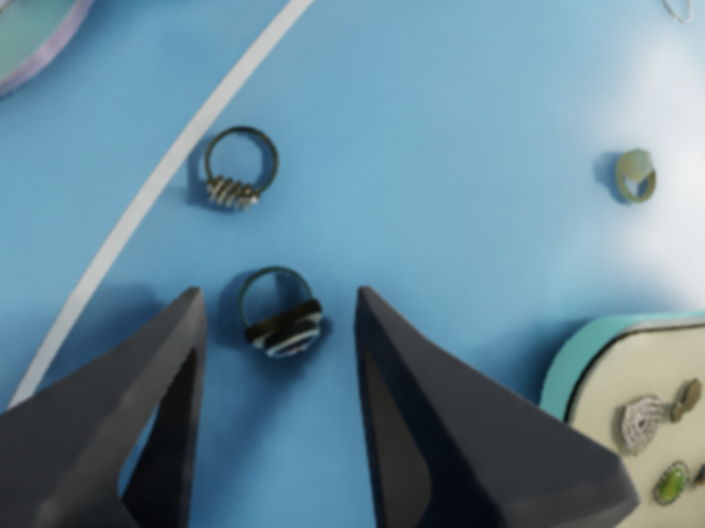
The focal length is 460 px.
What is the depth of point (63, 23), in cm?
9.8
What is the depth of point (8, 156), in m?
0.104
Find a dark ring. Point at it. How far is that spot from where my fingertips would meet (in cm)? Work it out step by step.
Where the fingertips would meet: at (280, 306), depth ≈ 11.2 cm
Dark ring: at (291, 323), depth ≈ 10.9 cm
Ahead = object depth − fingertip depth = 10.9 − 11.2 = -0.3 cm
Right of the fingertips ≈ 0.3 cm
Down from the fingertips ≈ 0.4 cm
Distance = √(ahead² + right² + down²) = √((-0.3)² + 0.3² + 0.4²) = 0.6 cm
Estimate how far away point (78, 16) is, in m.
0.101
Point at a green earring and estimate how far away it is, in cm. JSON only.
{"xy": [671, 477], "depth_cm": 9.6}
